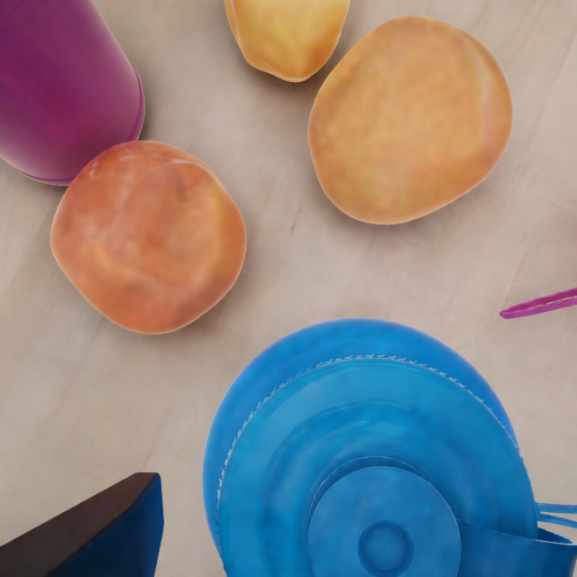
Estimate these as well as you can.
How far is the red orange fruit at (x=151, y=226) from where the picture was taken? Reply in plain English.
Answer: About 221 mm from the camera.
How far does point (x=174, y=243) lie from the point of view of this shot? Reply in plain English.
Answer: I'd estimate 222 mm.
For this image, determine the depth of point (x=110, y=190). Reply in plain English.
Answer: Depth: 225 mm.
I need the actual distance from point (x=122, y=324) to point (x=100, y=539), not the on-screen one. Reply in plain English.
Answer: The distance is about 169 mm.
